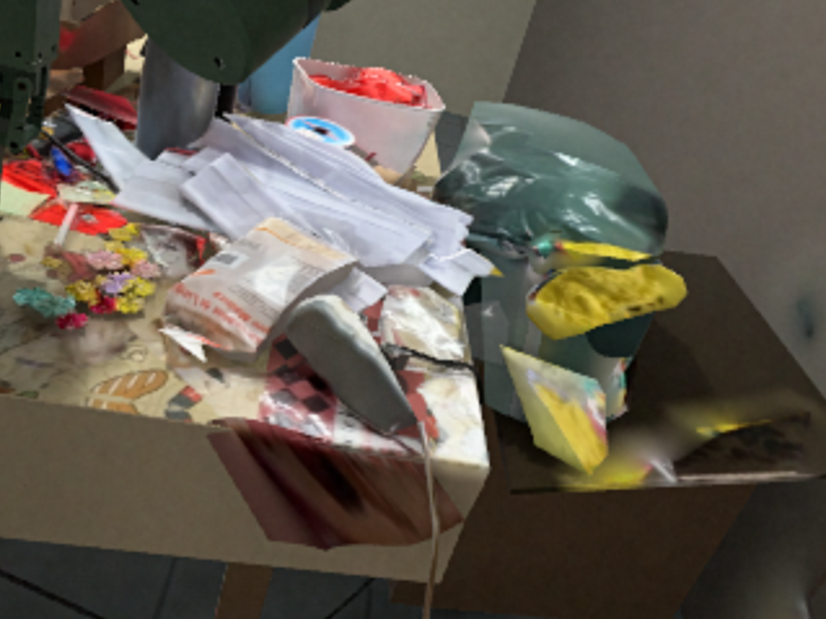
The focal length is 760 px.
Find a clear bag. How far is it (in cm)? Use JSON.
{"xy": [480, 325], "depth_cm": 69.8}
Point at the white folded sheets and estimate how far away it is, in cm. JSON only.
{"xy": [374, 247], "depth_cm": 69.6}
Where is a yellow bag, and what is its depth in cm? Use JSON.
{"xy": [578, 291], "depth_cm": 82.4}
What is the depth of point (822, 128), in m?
1.435
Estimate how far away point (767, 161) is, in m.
1.579
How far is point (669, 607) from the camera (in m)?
1.451
